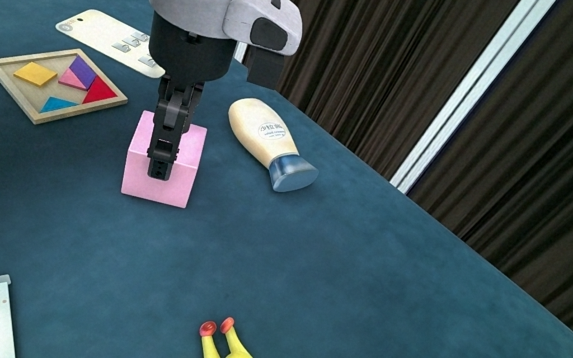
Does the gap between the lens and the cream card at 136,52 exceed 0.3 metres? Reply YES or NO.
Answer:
YES
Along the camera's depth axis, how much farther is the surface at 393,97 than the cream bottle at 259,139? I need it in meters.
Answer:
0.423
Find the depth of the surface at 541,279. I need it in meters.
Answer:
0.861
